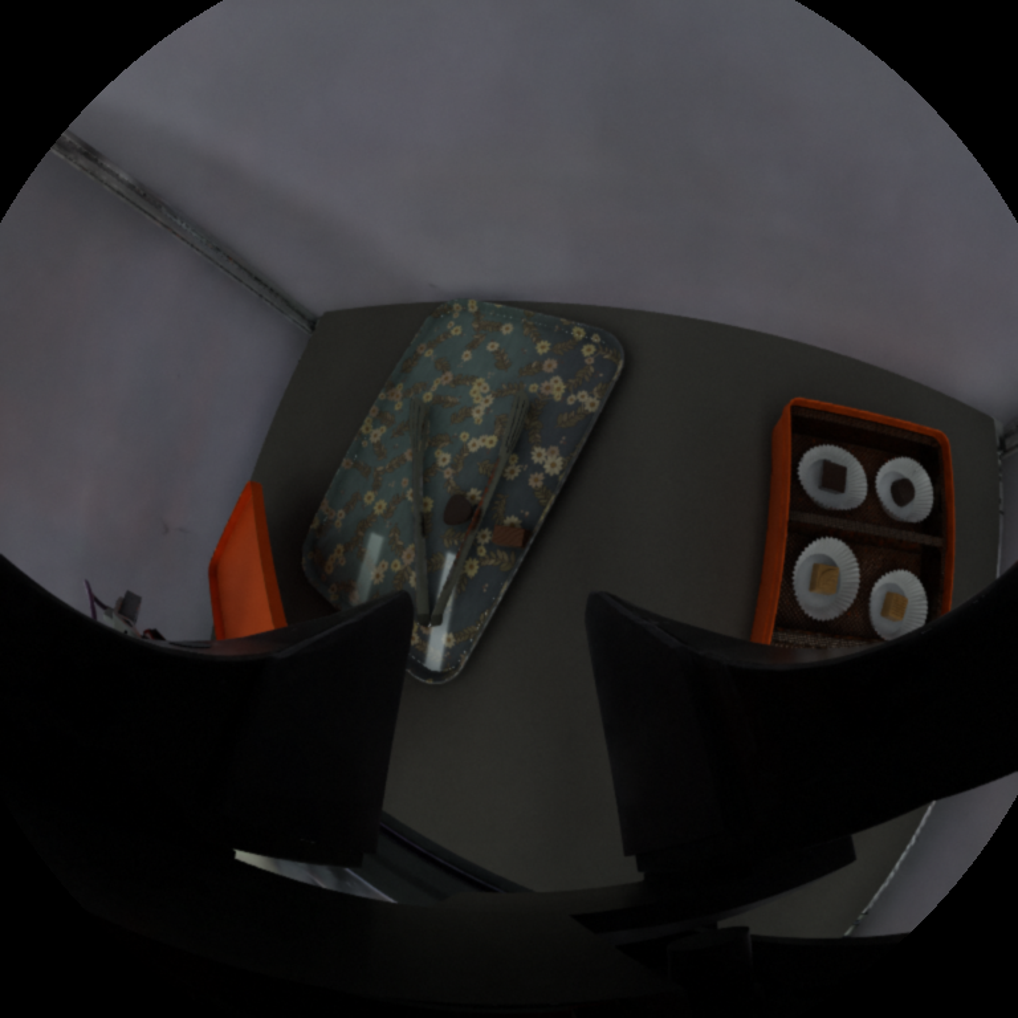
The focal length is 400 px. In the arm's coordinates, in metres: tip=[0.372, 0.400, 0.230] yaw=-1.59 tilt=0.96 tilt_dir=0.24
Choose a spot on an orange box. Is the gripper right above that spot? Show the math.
Orange box: at (774, 525)
Spot straight below the gripper: (609, 597)
Offset right in the picture ≈ 0.163 m
Offset up in the picture ≈ 0.053 m
Picture right, in the arm's axes = (cos(yaw), sin(yaw)) = (cos(-1.59), sin(-1.59)) = (-0.019, -1.000)
Picture up, in the arm's axes = (-sin(yaw), cos(yaw)) = (1.000, -0.019)
Move = offset right · picture right + offset up · picture up = 0.163 · (-0.019, -1.000) + 0.053 · (1.000, -0.019) = (0.050, -0.164) m
New position = tip + move = (0.372, 0.400) + (0.050, -0.164) = (0.422, 0.236) m
Length of the move = √(0.050² + (-0.164)²) = 0.171 m
Lined up (within 0.02 m)? 0.171 ≥ 0.02, so no
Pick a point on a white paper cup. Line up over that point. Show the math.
White paper cup: at (923, 480)
Spot straight below the gripper: (609, 597)
Offset right in the picture ≈ 0.354 m
Offset up in the picture ≈ 0.082 m
Picture right, in the arm's axes = (cos(yaw), sin(yaw)) = (cos(-1.59), sin(-1.59)) = (-0.019, -1.000)
Picture up, in the arm's axes = (-sin(yaw), cos(yaw)) = (1.000, -0.019)
Move = offset right · picture right + offset up · picture up = 0.354 · (-0.019, -1.000) + 0.082 · (1.000, -0.019) = (0.075, -0.356) m
New position = tip + move = (0.372, 0.400) + (0.075, -0.356) = (0.447, 0.044) m
Length of the move = √(0.075² + (-0.356)²) = 0.364 m
Already lined up (within 0.02 m)? 0.364 ≥ 0.02, so no
